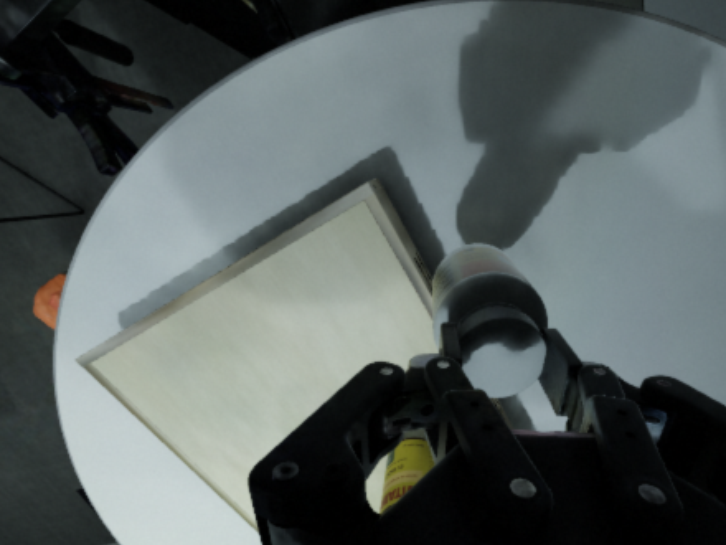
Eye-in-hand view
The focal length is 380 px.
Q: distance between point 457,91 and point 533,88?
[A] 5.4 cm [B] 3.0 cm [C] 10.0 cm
A
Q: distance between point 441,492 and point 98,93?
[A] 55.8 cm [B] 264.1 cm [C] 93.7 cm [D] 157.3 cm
A
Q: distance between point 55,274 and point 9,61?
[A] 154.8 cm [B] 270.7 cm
A
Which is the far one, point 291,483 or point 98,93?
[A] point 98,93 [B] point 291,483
A
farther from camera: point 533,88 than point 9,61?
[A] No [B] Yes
A
